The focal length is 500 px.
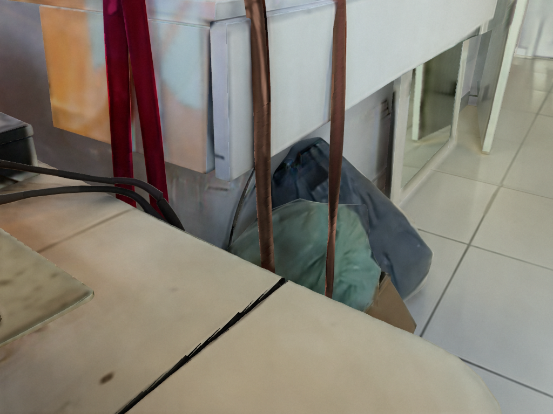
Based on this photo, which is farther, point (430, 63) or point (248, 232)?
point (430, 63)

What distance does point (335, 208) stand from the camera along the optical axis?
567 millimetres

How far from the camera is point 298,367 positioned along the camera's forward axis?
0.718 feet

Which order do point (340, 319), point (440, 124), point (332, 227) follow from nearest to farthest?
point (340, 319) → point (332, 227) → point (440, 124)

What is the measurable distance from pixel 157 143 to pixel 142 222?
11.3 centimetres

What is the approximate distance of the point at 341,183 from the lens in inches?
44.19

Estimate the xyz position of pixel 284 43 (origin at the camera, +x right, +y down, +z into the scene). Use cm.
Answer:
(0.7, -13.4, 41.0)

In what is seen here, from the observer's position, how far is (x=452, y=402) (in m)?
0.204

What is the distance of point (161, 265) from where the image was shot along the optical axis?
284 millimetres

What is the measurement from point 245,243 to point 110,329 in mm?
623

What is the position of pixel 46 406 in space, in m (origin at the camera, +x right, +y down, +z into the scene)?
(-0.091, 0.079, 0.198)

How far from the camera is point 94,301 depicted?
0.255 metres

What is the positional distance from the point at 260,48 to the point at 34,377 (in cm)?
26.5

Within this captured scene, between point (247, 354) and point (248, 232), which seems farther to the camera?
point (248, 232)

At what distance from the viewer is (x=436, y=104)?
1.816m

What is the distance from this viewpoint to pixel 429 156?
1.901m

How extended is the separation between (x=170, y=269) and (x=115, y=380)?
81 mm

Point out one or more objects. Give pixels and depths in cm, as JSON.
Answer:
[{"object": "brown leather handbag", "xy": [259, 8], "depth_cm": 35.7}, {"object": "red handbag", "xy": [119, 22], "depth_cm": 38.0}, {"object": "black power cord", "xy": [98, 188], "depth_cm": 34.5}]
